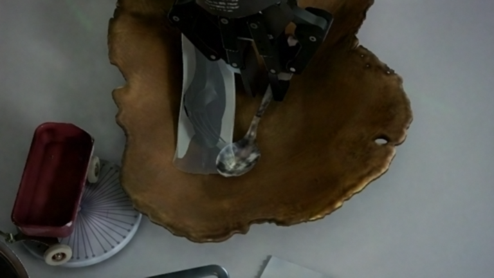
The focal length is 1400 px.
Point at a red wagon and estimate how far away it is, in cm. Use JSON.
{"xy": [57, 208], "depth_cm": 110.0}
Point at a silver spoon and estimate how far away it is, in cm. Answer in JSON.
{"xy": [246, 161], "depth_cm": 113.5}
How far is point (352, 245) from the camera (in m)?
1.096
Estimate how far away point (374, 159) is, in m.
1.079
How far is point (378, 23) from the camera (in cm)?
123.1
